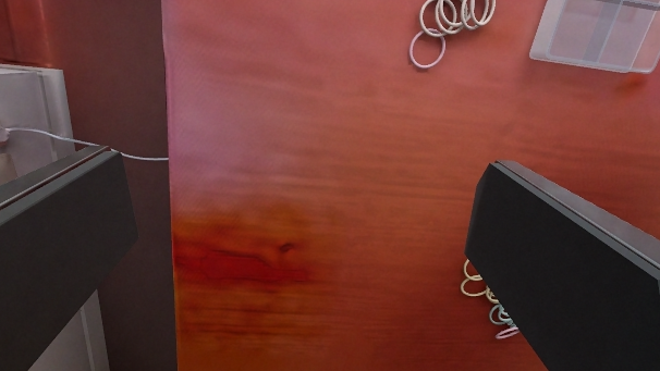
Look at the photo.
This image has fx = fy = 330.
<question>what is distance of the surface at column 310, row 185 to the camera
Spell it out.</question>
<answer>two hundred eight millimetres</answer>
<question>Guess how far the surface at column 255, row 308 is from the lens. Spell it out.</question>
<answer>two hundred thirty-seven millimetres</answer>
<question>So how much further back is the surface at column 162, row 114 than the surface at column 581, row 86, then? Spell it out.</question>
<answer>six hundred thirty-nine millimetres</answer>
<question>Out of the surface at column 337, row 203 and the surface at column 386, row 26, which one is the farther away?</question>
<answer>the surface at column 337, row 203</answer>
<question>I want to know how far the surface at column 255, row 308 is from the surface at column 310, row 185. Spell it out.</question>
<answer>one hundred four millimetres</answer>
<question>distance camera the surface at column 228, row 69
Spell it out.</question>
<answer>one hundred seventy-eight millimetres</answer>
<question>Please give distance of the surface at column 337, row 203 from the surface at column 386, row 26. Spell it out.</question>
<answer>one hundred eight millimetres</answer>
